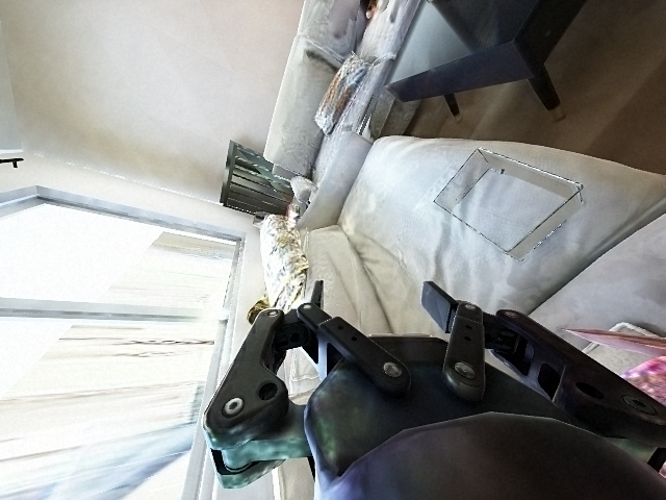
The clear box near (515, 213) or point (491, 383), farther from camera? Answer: The clear box near (515, 213).
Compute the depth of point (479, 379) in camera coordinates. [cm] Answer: About 6.3 cm.
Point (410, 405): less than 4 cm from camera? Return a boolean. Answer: False
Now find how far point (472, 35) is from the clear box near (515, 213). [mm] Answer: About 597 mm.
